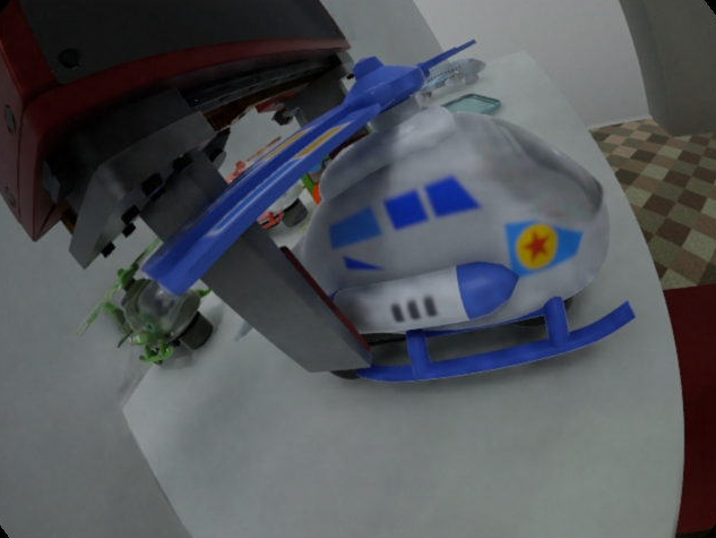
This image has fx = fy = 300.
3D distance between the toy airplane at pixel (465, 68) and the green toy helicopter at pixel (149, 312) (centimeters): 72.3
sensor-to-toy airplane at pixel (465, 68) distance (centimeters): 54.5
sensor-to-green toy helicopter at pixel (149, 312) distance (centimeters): 23.3
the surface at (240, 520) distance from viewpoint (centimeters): 10.6
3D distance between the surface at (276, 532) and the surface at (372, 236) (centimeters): 13.2
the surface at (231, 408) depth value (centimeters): 17.9
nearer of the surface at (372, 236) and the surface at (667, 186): surface at (372, 236)
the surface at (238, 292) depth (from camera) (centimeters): 7.2
